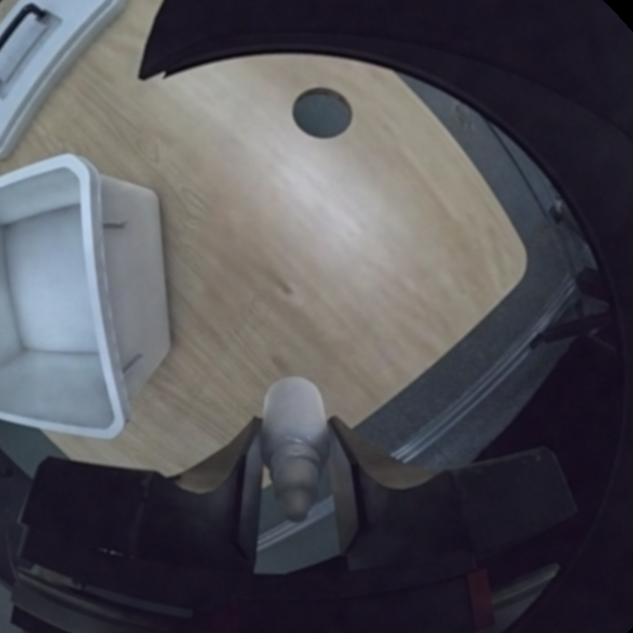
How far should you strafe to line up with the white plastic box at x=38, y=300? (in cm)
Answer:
27.7 cm left
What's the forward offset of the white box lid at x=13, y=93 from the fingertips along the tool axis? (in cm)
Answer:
22.2 cm
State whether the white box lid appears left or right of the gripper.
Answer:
left
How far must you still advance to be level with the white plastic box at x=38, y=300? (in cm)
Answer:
15.1 cm
